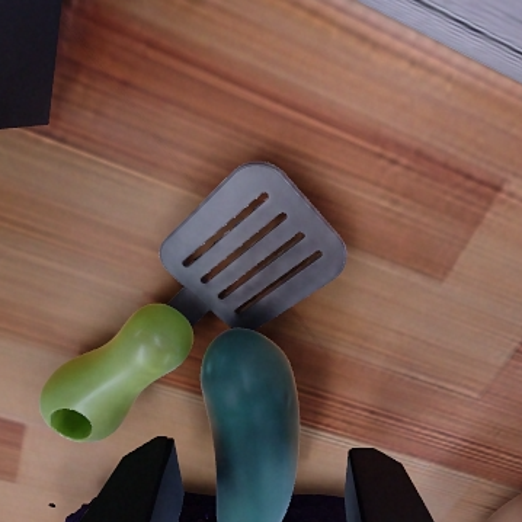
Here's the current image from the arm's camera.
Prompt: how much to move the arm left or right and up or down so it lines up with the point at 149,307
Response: Left by 1.1 in / up by 1.8 in.

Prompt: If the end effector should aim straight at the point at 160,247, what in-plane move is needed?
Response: Left by 1.0 in / up by 2.3 in.

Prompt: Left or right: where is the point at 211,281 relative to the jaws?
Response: Left.

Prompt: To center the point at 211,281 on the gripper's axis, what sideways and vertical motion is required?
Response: Left by 0.5 in / up by 2.0 in.

